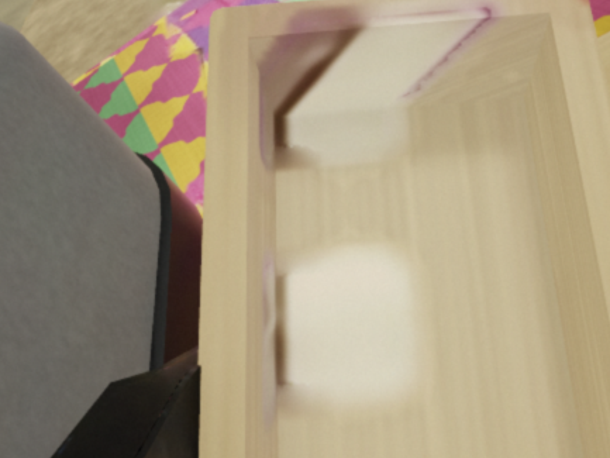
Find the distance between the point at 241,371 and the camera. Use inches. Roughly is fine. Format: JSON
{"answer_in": 4}
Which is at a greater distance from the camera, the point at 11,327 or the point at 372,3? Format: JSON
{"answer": "point at 11,327"}
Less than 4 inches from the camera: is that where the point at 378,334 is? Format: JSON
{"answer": false}
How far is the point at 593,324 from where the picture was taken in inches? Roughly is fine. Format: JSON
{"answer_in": 4}
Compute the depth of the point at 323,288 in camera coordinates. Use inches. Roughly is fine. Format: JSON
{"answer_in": 6}
